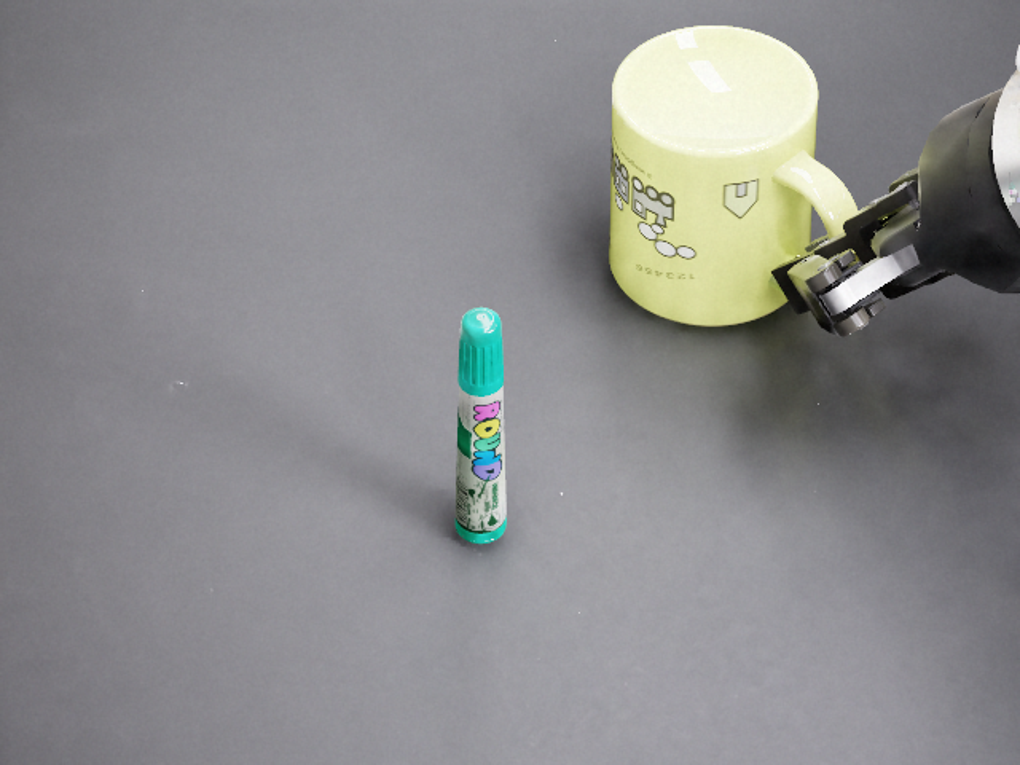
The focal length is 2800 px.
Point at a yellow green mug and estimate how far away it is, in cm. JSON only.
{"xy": [732, 211], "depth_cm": 113.6}
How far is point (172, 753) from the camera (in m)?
1.032
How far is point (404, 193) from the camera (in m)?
1.242
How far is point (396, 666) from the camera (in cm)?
106.1
